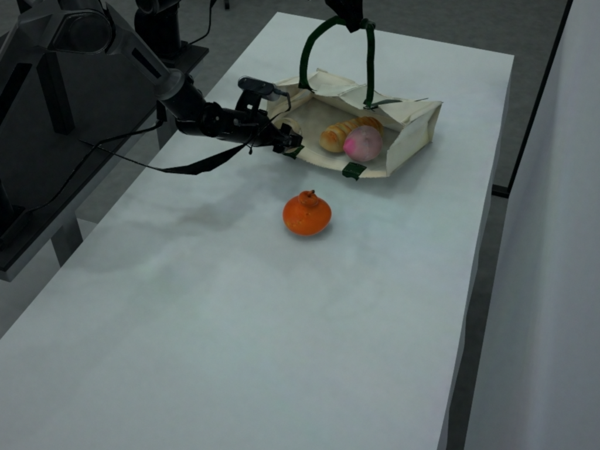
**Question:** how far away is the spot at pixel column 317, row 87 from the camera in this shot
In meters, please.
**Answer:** 1.34 m

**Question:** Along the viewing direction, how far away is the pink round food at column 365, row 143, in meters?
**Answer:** 1.26 m

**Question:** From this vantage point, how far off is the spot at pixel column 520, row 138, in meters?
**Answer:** 2.70 m

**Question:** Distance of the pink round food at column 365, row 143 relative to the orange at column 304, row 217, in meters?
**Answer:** 0.21 m

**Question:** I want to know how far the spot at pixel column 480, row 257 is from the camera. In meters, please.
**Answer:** 2.20 m

